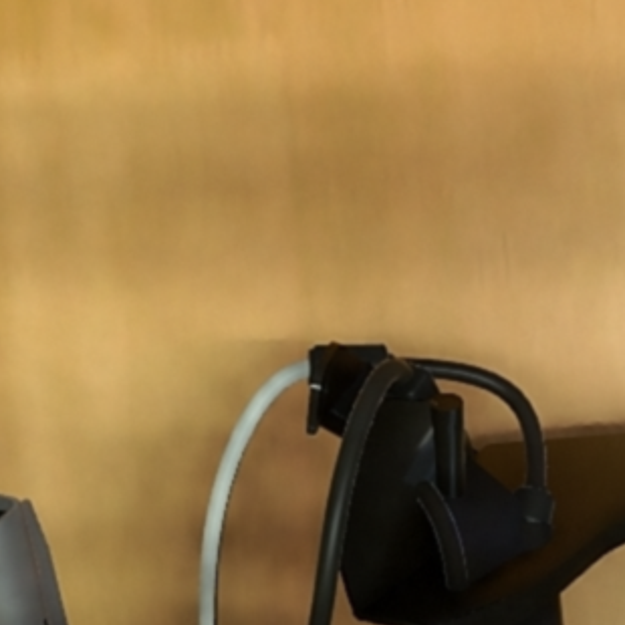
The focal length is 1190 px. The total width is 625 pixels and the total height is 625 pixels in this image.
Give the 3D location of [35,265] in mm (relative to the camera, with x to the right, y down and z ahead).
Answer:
(-69, -11, 298)

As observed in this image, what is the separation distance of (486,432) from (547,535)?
65mm

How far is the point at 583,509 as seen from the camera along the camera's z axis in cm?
23.3

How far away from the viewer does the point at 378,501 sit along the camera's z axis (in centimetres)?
21.6

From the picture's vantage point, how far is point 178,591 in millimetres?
288

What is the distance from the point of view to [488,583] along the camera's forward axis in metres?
0.21

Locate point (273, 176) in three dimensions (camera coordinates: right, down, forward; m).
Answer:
(-0.010, -0.032, 0.296)

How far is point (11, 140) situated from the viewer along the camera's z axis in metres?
0.30

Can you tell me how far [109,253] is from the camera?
11.70 inches

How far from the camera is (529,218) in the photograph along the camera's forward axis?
0.953ft

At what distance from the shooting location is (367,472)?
21.5 cm

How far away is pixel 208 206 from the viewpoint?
29.6 centimetres

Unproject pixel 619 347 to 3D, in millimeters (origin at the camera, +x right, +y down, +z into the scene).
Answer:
(73, 9, 286)
